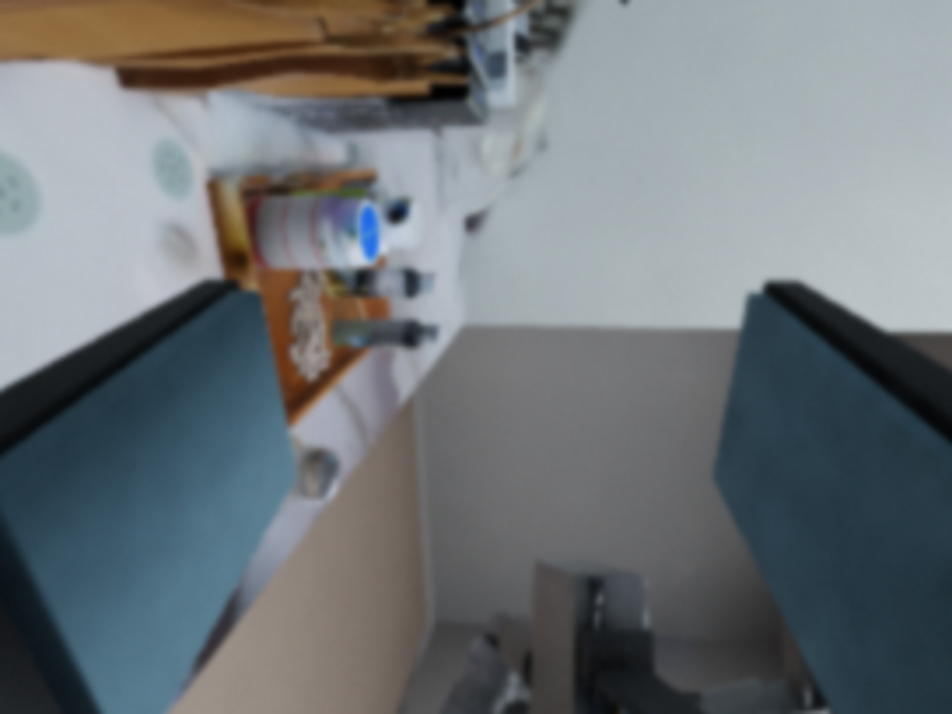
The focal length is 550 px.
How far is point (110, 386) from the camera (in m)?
0.04
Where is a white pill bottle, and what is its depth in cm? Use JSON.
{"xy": [306, 222], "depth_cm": 37.8}
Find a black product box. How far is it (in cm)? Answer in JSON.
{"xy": [449, 99], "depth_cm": 40.6}
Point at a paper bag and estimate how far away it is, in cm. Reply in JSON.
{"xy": [131, 78], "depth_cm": 29.3}
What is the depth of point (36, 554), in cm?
3.6
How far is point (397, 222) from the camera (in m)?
0.44
